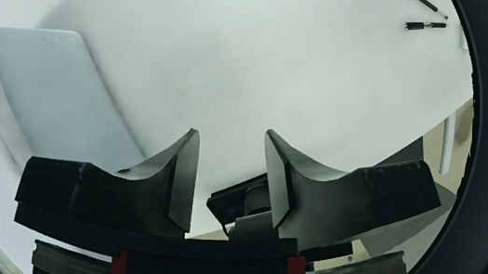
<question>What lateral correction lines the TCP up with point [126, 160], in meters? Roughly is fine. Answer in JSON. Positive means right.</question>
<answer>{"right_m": -0.17}</answer>
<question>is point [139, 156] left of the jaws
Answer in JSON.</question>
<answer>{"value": true}</answer>
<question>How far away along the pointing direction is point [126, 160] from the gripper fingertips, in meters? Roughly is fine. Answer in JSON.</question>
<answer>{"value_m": 0.06}</answer>
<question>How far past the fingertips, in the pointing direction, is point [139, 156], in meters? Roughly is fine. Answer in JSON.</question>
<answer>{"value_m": 0.09}</answer>
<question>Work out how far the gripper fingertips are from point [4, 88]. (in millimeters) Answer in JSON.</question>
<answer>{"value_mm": 234}</answer>
